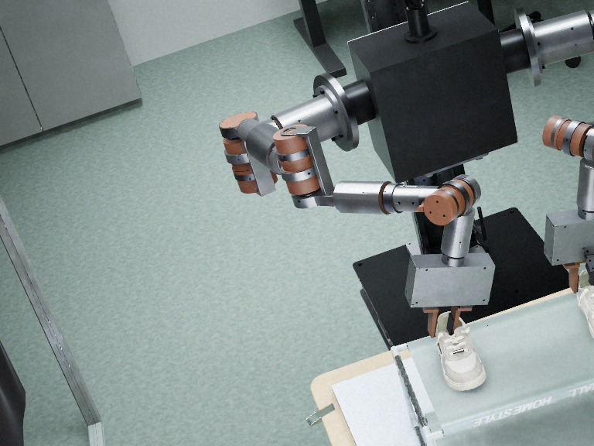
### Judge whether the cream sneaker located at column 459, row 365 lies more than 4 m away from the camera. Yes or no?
No

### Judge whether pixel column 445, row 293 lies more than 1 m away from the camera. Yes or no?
Yes

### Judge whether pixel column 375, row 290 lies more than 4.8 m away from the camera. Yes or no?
No

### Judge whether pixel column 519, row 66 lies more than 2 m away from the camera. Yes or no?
Yes

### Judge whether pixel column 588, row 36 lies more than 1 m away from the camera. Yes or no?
Yes

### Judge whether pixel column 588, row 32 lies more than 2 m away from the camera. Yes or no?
Yes

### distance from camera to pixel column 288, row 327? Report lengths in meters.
About 3.71 m

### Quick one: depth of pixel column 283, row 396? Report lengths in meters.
About 3.46 m

